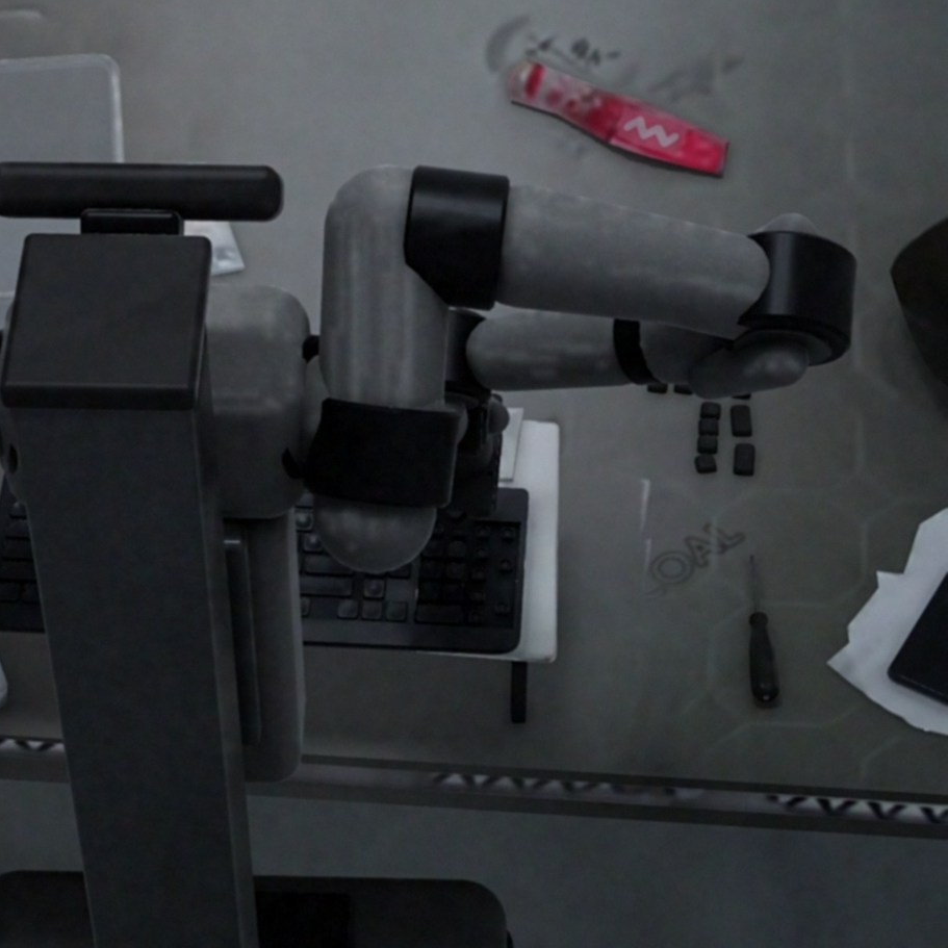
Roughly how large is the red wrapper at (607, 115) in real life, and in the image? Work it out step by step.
Physical size: about 23.8 cm
Edge pixels: (506, 79), (726, 157)
Apparent size = sqrt((726 - 506)^2 + (157 - 79)^2) = 233 px
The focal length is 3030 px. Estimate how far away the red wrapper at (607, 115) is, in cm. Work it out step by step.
Depth = focal length * physical size / apparent size = 3030 * 23.8 / 233 = 309.5 cm
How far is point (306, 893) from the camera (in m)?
2.67
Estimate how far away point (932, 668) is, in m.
2.48
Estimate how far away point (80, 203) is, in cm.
182.2
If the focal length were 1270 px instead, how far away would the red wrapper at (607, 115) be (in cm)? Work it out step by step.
Depth = focal length * physical size / apparent size = 1270 * 23.8 / 233 = 129.7 cm
